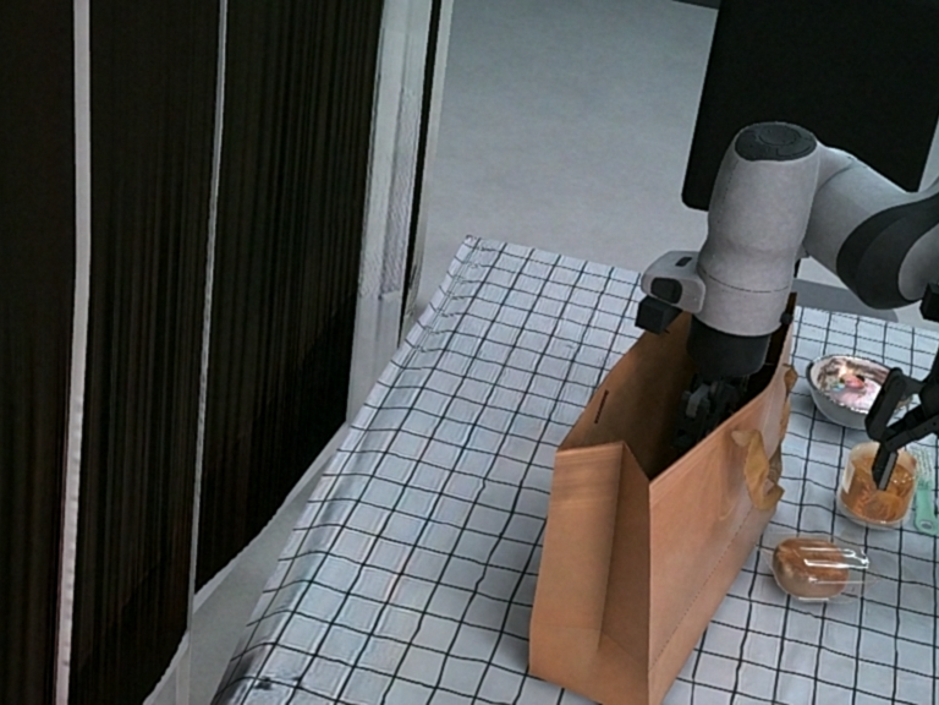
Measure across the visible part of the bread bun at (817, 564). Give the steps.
Actual span ≈ 7.4 cm
Opposite edges: (814, 533), (821, 602)
Span in the image = √((821 - 814)² + (602 - 533)²) = 69 px
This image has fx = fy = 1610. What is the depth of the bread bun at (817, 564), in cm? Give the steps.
Distance = focal length × actual span / span in the image = 1610 × 7.4 / 69 = 172.7 cm
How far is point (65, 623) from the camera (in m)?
1.537
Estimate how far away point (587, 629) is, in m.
1.471
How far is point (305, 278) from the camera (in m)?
2.289
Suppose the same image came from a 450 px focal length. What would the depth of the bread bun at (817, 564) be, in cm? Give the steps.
Distance = focal length × actual span / span in the image = 450 × 7.4 / 69 = 48.3 cm
